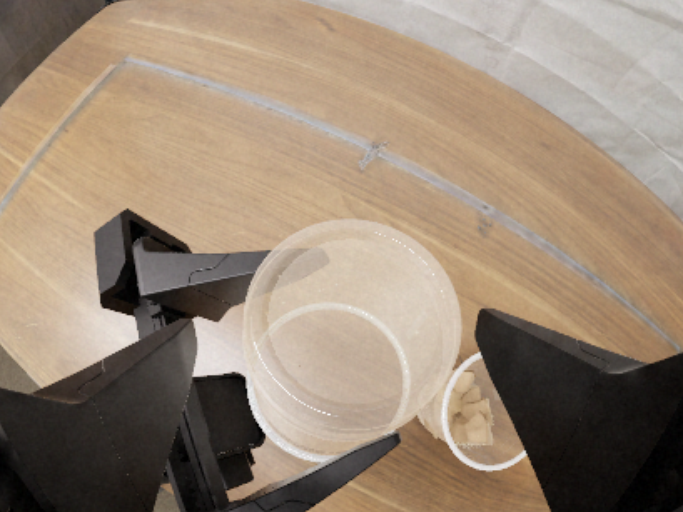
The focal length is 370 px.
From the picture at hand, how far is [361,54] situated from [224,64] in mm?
211

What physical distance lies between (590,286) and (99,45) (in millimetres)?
895

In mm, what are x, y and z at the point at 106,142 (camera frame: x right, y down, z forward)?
(-327, -170, 440)

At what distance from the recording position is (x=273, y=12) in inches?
22.07

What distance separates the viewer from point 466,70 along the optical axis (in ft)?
1.798

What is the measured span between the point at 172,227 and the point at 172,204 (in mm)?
32

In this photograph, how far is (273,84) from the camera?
19.45 inches

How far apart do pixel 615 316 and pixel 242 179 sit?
0.534 meters

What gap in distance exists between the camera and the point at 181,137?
1.476 ft

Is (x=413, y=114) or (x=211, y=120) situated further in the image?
(x=413, y=114)

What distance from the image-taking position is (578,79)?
459mm

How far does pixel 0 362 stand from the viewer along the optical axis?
1045 millimetres

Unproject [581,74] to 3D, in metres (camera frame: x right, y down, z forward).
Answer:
(0.371, -0.285, 0.449)

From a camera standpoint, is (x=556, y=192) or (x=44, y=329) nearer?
(x=44, y=329)

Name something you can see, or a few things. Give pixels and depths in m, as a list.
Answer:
- empty clear plastic cup (316, 307): 0.100 m

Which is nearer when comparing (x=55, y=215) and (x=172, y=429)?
(x=172, y=429)

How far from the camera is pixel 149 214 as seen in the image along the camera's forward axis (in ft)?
1.339

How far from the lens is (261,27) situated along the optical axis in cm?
54.2
